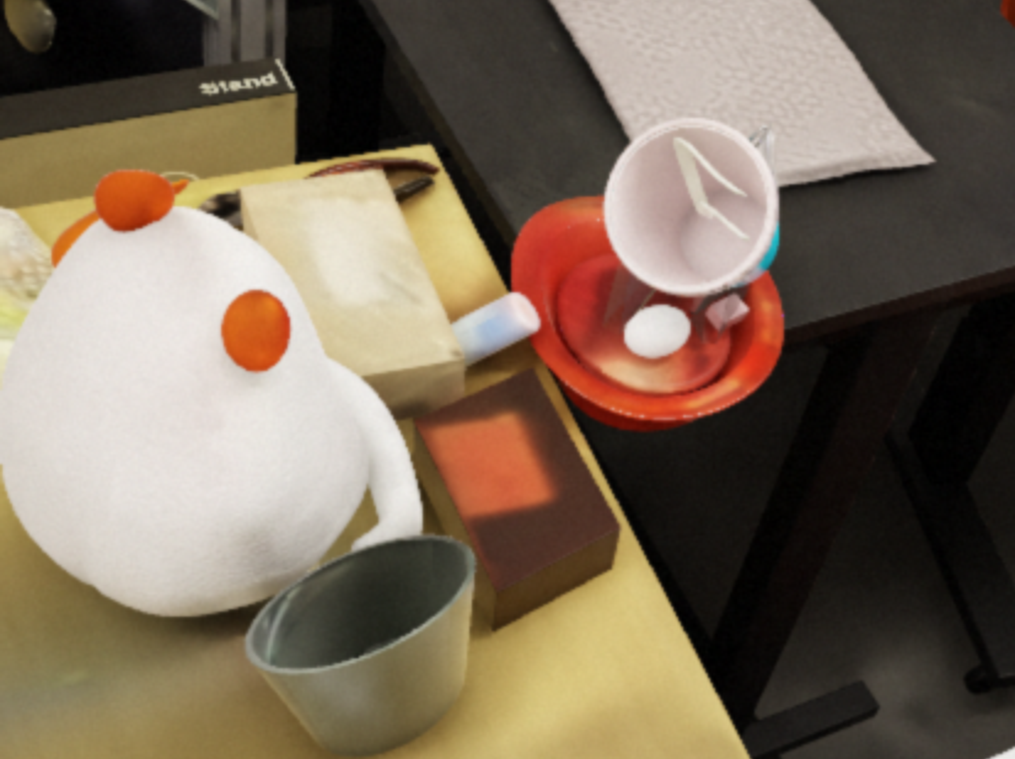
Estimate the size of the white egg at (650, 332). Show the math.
Physical size ~ 4.1 cm
Edges: (624, 339), (690, 323)
Size in the image = sqrt((690 - 624)**2 + (339 - 323)**2) = 68 px
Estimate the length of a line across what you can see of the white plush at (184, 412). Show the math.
Physical size ~ 17.1 cm
Edges: (25, 530), (310, 319)
Size in the image = sqrt((310 - 25)**2 + (530 - 319)**2) = 355 px
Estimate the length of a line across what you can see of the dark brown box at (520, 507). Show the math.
Physical size ~ 11.9 cm
Edges: (466, 398), (564, 593)
Size in the image = sqrt((564 - 466)**2 + (593 - 398)**2) = 218 px
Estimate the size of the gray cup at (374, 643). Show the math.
Physical size ~ 10.2 cm
Edges: (292, 710), (474, 565)
Size in the image = sqrt((474 - 292)**2 + (710 - 565)**2) = 233 px
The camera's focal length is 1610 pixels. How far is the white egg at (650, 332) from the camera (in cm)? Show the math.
Depth = focal length * physical size / size in the image = 1610 * 4.1 / 68 = 97.1 cm
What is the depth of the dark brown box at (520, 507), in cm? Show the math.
Depth = focal length * physical size / size in the image = 1610 * 11.9 / 218 = 87.9 cm
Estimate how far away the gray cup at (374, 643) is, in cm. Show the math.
Depth = focal length * physical size / size in the image = 1610 * 10.2 / 233 = 70.5 cm
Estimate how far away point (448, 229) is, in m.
1.015
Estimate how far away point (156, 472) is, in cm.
69.0
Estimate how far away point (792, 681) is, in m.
1.761
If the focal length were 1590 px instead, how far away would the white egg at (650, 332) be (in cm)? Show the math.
Depth = focal length * physical size / size in the image = 1590 * 4.1 / 68 = 95.9 cm
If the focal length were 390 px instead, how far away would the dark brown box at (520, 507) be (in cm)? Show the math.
Depth = focal length * physical size / size in the image = 390 * 11.9 / 218 = 21.3 cm
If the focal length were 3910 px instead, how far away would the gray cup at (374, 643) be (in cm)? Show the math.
Depth = focal length * physical size / size in the image = 3910 * 10.2 / 233 = 171.2 cm
